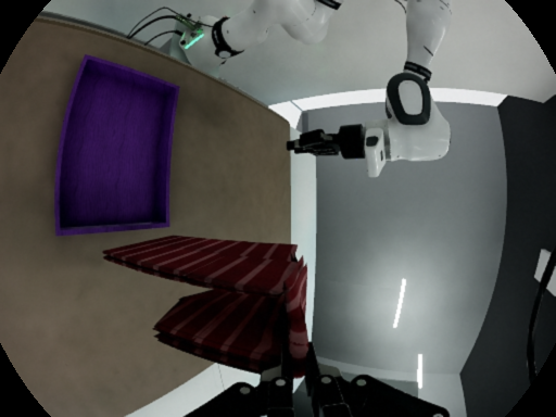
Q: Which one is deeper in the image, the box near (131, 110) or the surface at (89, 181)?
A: My answer is the box near (131, 110).
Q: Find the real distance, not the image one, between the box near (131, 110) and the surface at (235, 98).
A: The distance is about 13.0 inches.
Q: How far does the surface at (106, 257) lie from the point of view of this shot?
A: Roughly 7.6 inches.
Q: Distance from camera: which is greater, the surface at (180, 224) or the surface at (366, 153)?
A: The surface at (180, 224) is deeper.
